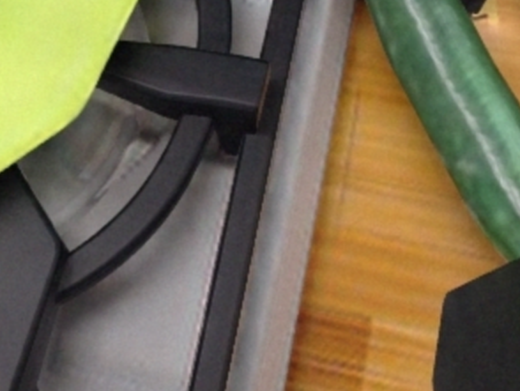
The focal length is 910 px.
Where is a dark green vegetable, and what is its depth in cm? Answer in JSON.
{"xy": [471, 85], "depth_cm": 17.1}
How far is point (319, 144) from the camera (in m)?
0.177
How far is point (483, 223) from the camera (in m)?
0.166
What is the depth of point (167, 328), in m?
0.161
